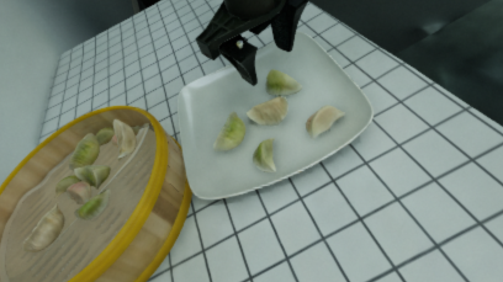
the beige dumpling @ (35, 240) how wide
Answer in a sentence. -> The real width of the beige dumpling @ (35, 240) is roughly 2.9 centimetres.
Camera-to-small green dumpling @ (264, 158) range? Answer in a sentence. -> The small green dumpling @ (264, 158) appears at a camera distance of 31.8 centimetres.
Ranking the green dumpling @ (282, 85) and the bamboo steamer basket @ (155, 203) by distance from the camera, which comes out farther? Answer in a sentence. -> Given the green dumpling @ (282, 85) and the bamboo steamer basket @ (155, 203), the farther one from the lens is the green dumpling.
